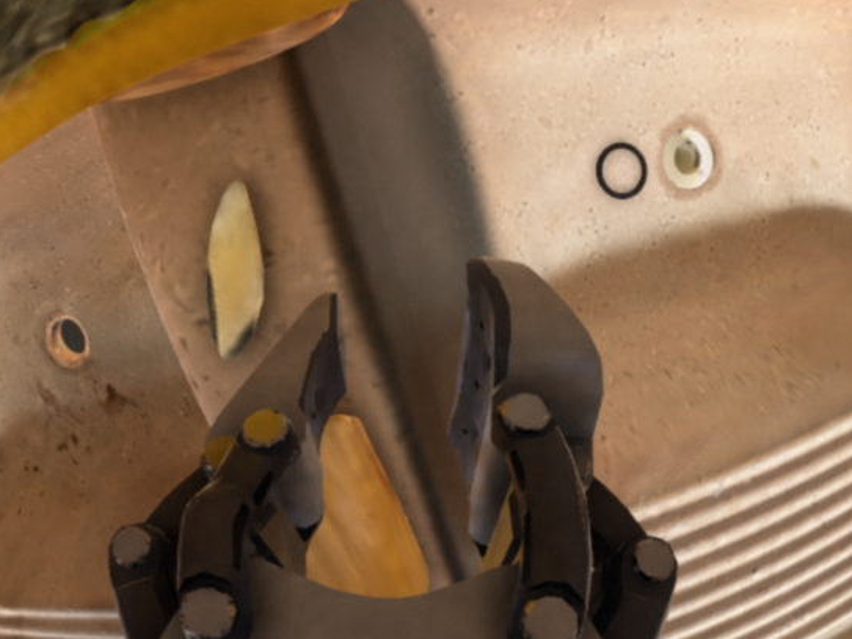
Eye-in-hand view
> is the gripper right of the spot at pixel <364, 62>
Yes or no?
yes
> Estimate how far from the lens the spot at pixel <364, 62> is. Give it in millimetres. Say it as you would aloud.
two hundred sixteen millimetres
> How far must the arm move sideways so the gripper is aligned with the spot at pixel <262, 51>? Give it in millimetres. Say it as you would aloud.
left by thirty-four millimetres
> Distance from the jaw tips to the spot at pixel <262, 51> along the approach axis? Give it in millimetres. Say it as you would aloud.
thirty millimetres
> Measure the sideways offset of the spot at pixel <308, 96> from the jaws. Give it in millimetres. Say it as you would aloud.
left by thirty millimetres
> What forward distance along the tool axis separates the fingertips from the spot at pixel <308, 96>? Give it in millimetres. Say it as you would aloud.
fifty-eight millimetres
